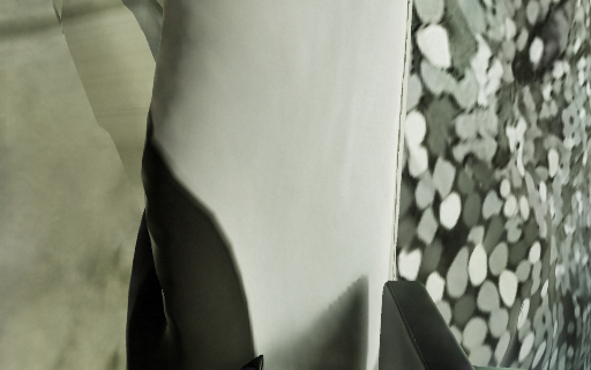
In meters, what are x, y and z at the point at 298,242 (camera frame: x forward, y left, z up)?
(0.090, 0.000, -0.008)

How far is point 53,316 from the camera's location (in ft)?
0.890

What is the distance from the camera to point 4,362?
0.865ft

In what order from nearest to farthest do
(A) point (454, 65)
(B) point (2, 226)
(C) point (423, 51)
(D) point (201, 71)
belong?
(D) point (201, 71), (B) point (2, 226), (C) point (423, 51), (A) point (454, 65)

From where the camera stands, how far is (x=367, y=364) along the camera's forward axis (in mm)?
122

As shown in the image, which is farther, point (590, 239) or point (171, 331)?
point (590, 239)

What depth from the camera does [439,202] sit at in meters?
0.705

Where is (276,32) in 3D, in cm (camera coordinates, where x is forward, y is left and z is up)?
(7.5, 0.2, 1.7)

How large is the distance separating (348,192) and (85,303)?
8.32 inches

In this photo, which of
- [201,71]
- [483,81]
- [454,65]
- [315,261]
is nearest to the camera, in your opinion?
[201,71]

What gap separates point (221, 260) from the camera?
7.5 centimetres

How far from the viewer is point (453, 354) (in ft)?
0.272

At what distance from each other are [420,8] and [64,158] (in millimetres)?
445

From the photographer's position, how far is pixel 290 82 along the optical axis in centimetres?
7.8

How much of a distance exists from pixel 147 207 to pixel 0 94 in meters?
0.192

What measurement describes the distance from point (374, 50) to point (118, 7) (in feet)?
0.668

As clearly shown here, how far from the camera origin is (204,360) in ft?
0.251

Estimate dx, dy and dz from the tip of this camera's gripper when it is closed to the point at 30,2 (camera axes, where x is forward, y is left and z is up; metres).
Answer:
(0.140, 0.108, 0.096)

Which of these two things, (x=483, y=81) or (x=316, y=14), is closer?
(x=316, y=14)

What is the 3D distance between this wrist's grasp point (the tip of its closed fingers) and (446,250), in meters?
0.649

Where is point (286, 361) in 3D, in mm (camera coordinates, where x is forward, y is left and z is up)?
(90, 1, -24)

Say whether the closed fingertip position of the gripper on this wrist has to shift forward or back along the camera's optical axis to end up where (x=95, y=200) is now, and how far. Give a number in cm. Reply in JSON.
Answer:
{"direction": "forward", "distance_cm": 16.3}

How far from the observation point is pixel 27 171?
0.252 m

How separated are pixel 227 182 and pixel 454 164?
66.7 cm

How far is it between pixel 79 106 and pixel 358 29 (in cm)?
19.7

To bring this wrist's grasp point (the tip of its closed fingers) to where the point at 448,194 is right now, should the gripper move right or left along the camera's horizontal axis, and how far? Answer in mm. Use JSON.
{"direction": "right", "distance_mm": 161}

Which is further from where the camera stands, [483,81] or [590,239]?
[590,239]
